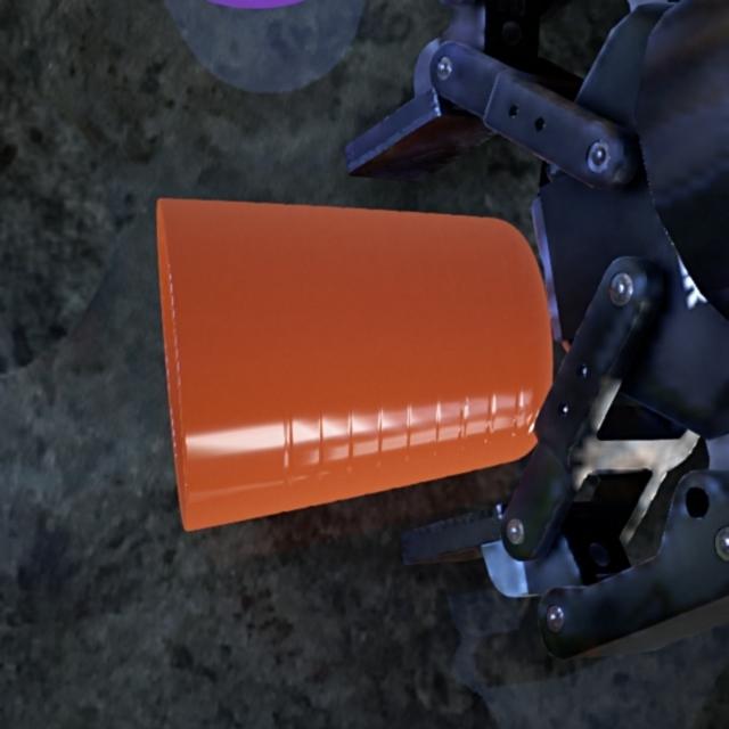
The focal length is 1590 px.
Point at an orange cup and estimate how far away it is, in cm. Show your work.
Location: (304, 301)
Opposite edges: (166, 365), (551, 335)
Apparent span = √((551 − 166)² + (365 − 335)²) = 386 px
Actual span ≈ 8.5 cm
Depth = focal length × actual span / apparent span = 1590 × 8.5 / 386 = 35.0 cm
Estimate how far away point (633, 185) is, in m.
0.296
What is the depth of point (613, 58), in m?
0.303
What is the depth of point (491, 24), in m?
0.339
